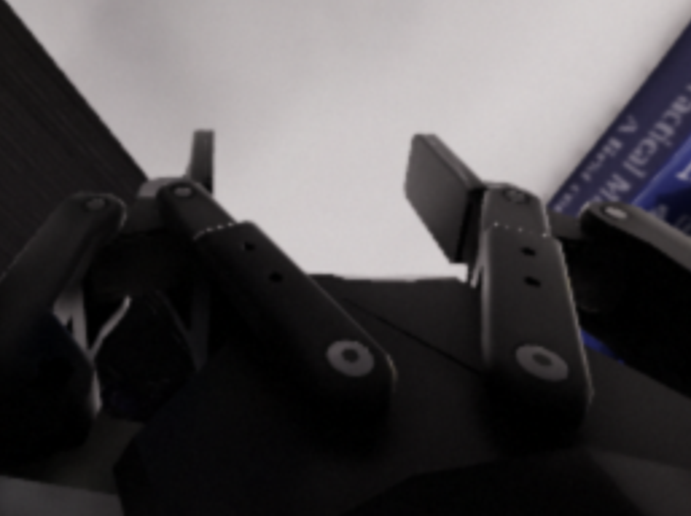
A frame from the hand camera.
Q1. What depth does the camera see the spot at (x=47, y=337) at?
A1. 74 millimeters

Q2. Which of these is closer to the viewer: the spot at (x=469, y=192) or the spot at (x=20, y=366)?
A2. the spot at (x=20, y=366)

Q3. From the camera, how far is the spot at (x=211, y=310)?
A3. 99 millimeters

Q4. does the spot at (x=321, y=350) sit closer to the lens than the spot at (x=151, y=124) does
True or false?
A4. true

Q5. Where along the depth axis is the spot at (x=436, y=114), counting from the camera?
A5. 296 millimeters

